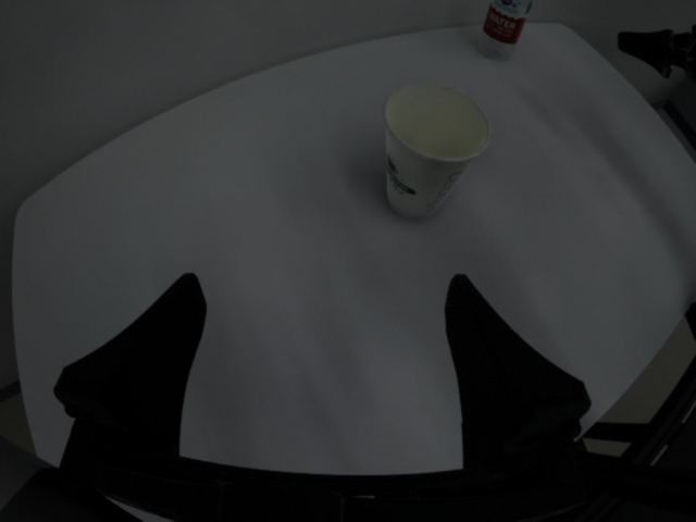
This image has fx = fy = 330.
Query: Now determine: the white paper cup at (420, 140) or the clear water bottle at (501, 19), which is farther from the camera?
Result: clear water bottle
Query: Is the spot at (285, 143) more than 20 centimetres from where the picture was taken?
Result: yes
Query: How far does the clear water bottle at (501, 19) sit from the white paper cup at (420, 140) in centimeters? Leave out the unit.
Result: 30.0
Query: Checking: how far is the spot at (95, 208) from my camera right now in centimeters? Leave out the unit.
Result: 34.1
